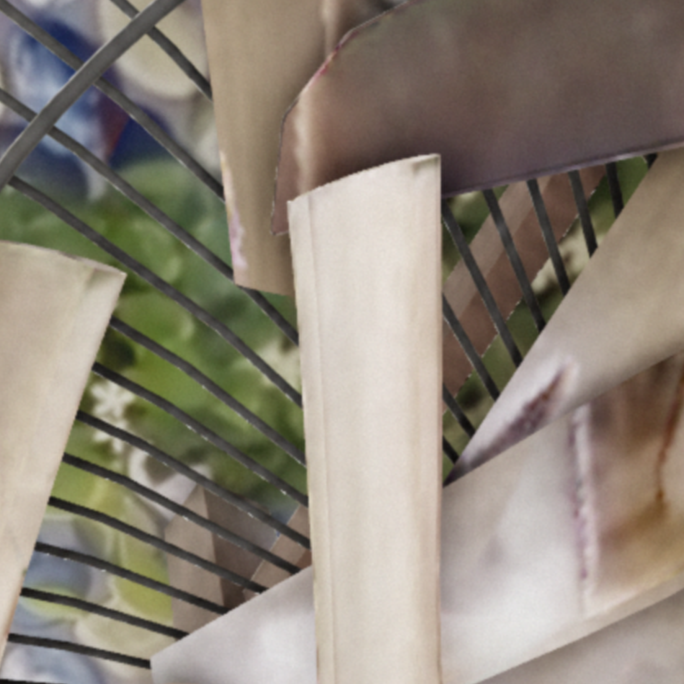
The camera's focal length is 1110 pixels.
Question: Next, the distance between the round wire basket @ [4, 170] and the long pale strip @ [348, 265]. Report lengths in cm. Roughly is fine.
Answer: 5cm

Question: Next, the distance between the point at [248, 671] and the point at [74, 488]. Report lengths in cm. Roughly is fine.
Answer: 31cm

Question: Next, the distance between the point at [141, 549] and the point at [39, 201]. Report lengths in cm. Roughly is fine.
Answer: 34cm

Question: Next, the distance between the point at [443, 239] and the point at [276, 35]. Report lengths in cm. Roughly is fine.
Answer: 29cm

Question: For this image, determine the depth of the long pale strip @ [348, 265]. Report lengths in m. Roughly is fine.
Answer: 0.15m

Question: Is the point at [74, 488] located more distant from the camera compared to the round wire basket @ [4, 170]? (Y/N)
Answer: Y

